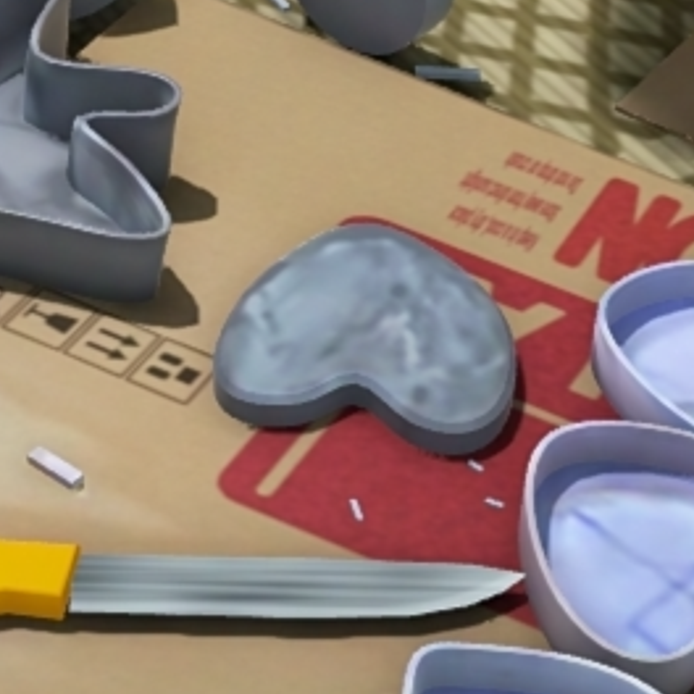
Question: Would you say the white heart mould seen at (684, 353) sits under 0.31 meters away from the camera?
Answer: No

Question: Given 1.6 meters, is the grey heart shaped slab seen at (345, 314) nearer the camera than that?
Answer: Yes

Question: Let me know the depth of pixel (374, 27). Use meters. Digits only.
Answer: 0.884

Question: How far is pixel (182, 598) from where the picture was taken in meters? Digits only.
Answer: 0.687

